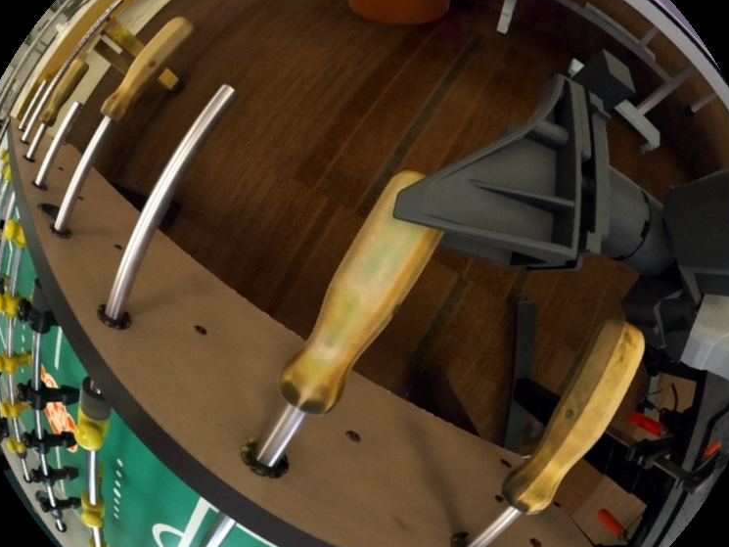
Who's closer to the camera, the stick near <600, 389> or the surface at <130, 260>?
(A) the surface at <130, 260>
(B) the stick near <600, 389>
(B)
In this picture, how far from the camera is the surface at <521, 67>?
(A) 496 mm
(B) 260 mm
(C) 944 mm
(C)
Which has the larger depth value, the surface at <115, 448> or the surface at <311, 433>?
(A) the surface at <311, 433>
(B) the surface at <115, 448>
(B)
